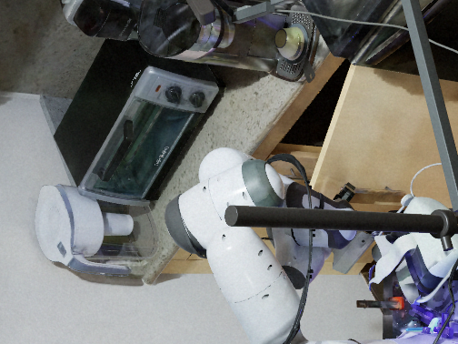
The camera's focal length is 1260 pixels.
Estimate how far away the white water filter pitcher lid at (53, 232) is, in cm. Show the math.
Actual size ~ 18.3 cm
Edge pixels: (48, 185), (56, 260)
Size in pixels = sqrt((56 - 48)**2 + (260 - 185)**2) = 75 px
Depth = focal length * actual size / size in pixels = 1260 * 18.3 / 75 = 307.4 cm
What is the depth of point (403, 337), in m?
2.34
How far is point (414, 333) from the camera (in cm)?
233.8
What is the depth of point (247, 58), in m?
2.65
